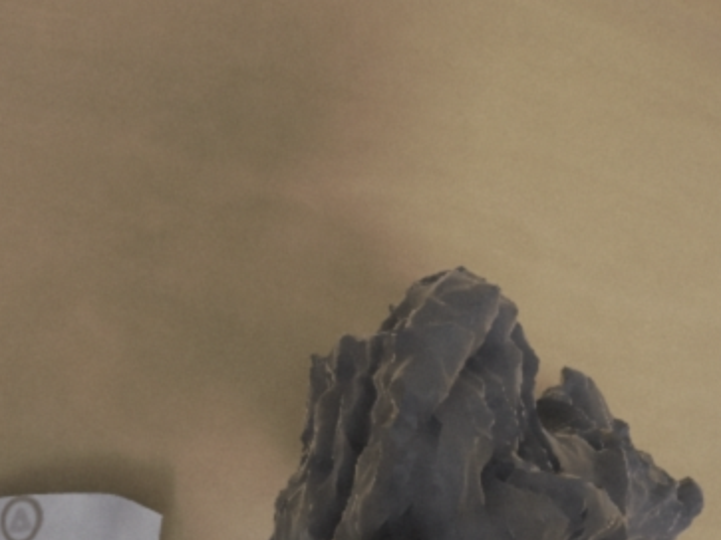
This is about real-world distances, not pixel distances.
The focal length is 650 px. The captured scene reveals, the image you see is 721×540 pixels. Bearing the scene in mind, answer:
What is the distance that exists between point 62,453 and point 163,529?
0.046 metres

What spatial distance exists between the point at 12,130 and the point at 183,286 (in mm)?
107

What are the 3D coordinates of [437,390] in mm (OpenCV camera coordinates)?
(8, 13, 66)

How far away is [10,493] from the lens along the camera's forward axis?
0.205m

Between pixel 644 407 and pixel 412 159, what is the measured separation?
0.446ft

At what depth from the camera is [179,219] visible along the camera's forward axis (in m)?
0.240

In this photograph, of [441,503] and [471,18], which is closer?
[441,503]

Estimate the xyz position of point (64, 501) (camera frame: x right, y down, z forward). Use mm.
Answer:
(-93, 70, 178)

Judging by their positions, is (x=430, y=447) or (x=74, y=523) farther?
(x=74, y=523)

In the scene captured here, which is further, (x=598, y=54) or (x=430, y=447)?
(x=598, y=54)

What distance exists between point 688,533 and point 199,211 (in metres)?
0.232

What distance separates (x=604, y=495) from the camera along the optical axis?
0.273ft

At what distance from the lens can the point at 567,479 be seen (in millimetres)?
76

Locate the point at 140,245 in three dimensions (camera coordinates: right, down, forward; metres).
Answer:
(-0.084, -0.010, 0.236)

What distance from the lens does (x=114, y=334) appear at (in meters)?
0.226

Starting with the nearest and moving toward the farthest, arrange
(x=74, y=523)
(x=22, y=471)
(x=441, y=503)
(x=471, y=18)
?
(x=441, y=503) → (x=74, y=523) → (x=22, y=471) → (x=471, y=18)

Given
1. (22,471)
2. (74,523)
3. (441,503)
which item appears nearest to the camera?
(441,503)

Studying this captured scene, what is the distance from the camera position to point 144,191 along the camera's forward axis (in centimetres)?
24.2

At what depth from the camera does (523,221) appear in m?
0.252

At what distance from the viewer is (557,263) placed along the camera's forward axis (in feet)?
0.814

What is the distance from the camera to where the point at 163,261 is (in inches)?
9.25

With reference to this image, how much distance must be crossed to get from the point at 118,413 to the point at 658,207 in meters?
0.235

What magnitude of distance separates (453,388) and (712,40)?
0.313m
